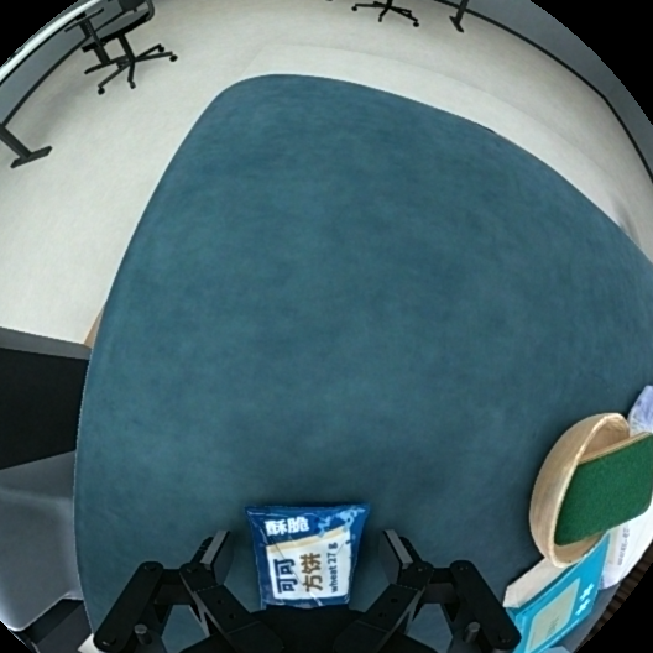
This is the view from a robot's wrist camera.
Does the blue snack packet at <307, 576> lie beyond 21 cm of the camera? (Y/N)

N

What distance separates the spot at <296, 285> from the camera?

Roughly 15.8 cm

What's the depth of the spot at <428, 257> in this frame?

Roughly 16.8 cm

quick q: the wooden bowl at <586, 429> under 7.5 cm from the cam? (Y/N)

N

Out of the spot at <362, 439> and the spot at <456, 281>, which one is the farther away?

The spot at <456, 281>

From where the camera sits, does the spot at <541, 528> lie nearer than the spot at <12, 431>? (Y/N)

Y

